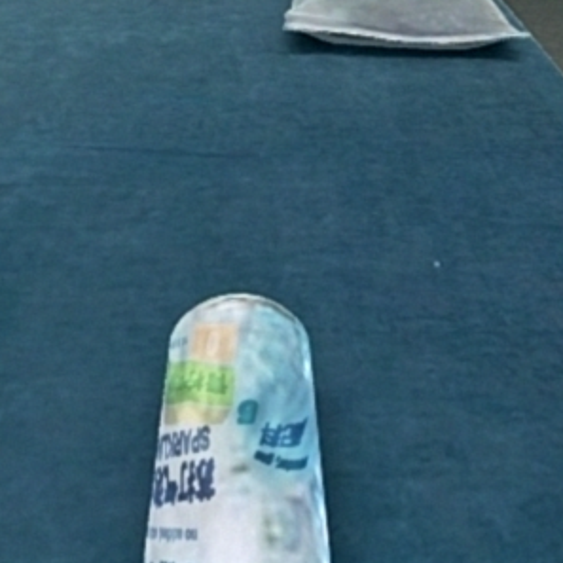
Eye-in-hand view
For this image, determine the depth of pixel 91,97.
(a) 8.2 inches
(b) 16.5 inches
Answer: b
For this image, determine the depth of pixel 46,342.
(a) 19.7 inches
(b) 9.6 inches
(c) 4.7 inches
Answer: b
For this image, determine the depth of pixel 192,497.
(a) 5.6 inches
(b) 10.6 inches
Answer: a
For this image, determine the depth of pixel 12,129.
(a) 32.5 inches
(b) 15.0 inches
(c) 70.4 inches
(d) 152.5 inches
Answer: b
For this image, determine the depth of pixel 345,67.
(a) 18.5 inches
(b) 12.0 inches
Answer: a
